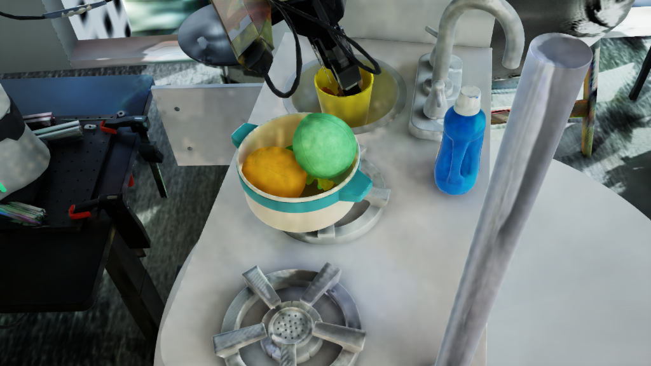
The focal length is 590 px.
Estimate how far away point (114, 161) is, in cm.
118.3
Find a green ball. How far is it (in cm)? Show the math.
Position in the image: (331, 140)
Edge pixels: (324, 113), (324, 178)
Apparent span = 178 - 113 = 65 px
True span ≈ 6.4 cm
Depth = focal length * true span / apparent span = 590 * 6.4 / 65 = 58.1 cm
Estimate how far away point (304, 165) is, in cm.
57.1
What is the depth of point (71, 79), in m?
1.363
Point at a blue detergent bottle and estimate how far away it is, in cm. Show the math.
Position in the image: (456, 148)
Edge pixels: (439, 147), (481, 153)
Apparent span = sqrt((481 - 439)^2 + (153 - 147)^2) = 42 px
True span ≈ 4.3 cm
Depth = focal length * true span / apparent span = 590 * 4.3 / 42 = 60.4 cm
